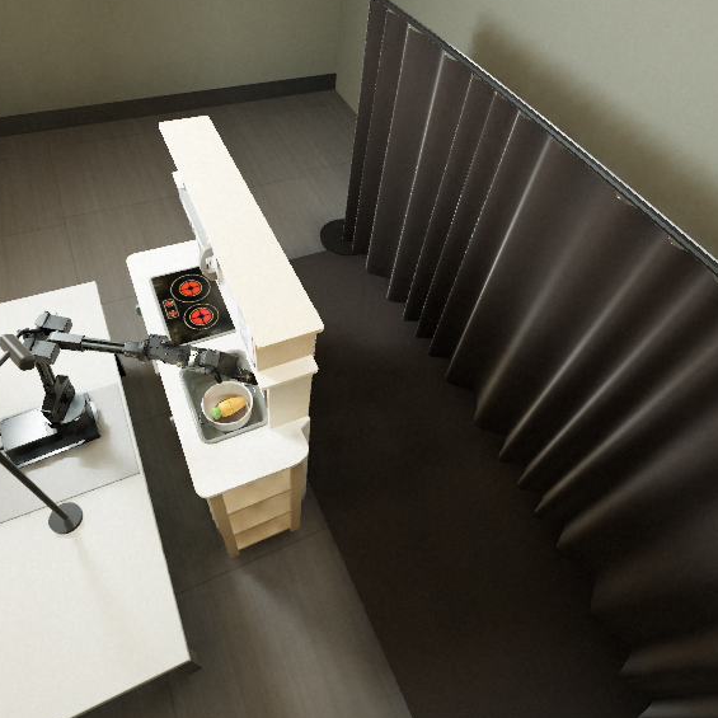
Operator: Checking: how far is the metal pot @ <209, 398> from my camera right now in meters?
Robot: 1.26 meters
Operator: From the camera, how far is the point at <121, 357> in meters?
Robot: 1.92 meters
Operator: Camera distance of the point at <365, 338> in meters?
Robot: 2.09 meters
